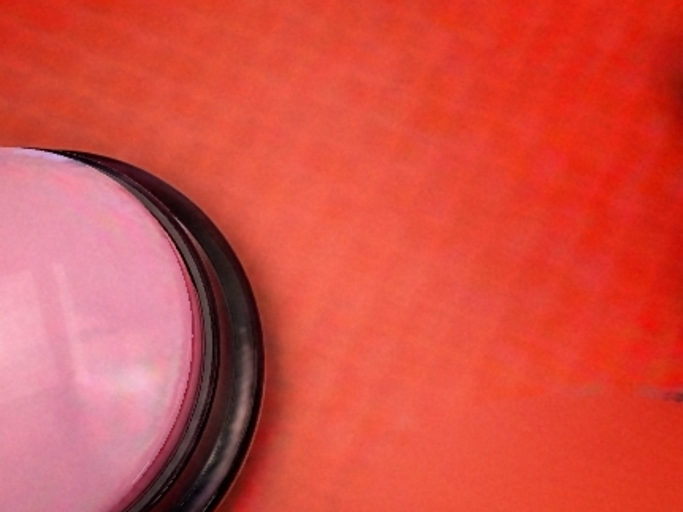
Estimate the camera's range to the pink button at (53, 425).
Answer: 16.8cm
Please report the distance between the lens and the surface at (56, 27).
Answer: 22.9cm
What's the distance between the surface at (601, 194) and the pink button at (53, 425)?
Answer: 11.4cm
